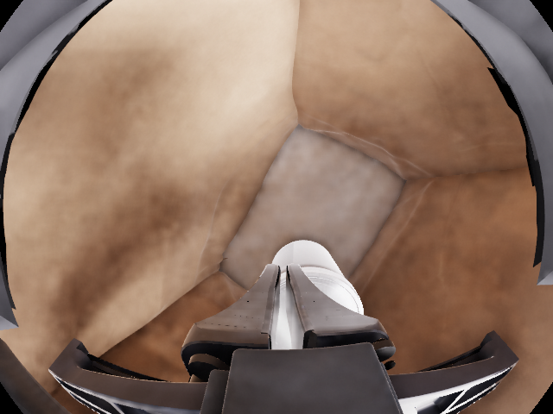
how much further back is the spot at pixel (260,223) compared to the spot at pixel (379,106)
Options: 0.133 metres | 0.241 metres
0.133 metres
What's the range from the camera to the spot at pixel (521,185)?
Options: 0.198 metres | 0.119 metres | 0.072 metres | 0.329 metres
0.072 metres
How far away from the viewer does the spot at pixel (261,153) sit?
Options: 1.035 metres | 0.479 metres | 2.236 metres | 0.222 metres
0.222 metres
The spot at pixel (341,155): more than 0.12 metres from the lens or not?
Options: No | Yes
Yes
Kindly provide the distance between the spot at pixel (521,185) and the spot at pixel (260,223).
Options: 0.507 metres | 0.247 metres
0.247 metres
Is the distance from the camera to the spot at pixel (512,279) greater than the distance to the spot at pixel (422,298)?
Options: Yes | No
No
